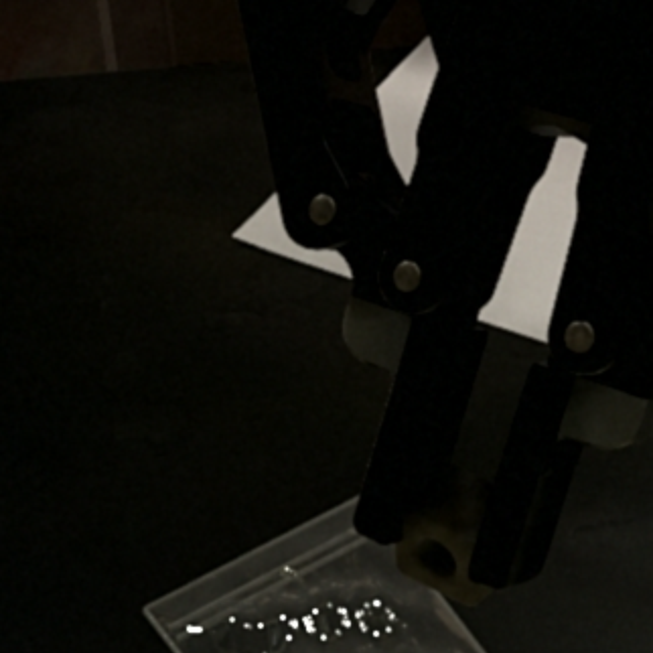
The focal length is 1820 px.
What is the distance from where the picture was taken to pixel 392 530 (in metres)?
0.304

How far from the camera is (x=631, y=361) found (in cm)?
28.5

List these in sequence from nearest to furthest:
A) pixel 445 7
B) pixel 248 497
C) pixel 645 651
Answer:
pixel 445 7 < pixel 645 651 < pixel 248 497

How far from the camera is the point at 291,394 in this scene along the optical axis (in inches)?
22.18

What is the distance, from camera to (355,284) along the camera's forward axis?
1.002ft

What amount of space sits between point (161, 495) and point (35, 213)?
14.7 cm

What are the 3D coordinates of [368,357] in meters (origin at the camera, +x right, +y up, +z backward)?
(0.007, -0.005, -0.304)

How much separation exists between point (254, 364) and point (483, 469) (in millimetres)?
85

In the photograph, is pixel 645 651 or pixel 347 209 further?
pixel 645 651

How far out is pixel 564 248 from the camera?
60.9 centimetres

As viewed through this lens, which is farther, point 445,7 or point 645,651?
point 645,651

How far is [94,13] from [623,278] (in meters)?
0.684

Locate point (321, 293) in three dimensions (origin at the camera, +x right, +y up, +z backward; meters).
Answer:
(-0.002, 0.011, -0.599)

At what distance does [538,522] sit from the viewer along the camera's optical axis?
299mm

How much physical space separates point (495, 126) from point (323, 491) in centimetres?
25.8

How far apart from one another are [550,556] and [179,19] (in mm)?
1134

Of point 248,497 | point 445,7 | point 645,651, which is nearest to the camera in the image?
point 445,7

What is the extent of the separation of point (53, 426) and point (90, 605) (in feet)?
0.240

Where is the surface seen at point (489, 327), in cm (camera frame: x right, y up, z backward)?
(5.2, 0.0, -58.3)

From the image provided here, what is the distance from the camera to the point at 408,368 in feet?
0.978

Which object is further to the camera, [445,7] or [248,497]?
[248,497]

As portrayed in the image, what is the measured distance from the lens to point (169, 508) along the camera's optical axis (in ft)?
1.737

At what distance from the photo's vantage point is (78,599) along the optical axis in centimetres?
50.5
